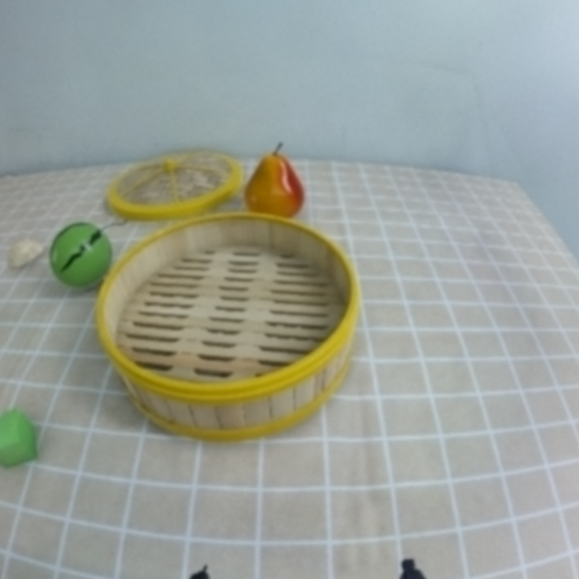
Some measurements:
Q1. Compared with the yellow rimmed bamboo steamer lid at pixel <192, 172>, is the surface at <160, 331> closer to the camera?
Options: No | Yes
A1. Yes

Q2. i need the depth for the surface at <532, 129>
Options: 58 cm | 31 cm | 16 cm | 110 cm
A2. 58 cm

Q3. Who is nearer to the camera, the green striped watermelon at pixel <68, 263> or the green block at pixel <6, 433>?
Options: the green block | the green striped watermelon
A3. the green block

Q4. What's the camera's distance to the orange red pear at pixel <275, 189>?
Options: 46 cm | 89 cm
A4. 46 cm

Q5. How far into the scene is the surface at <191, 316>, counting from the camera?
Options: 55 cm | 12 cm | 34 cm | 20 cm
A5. 34 cm

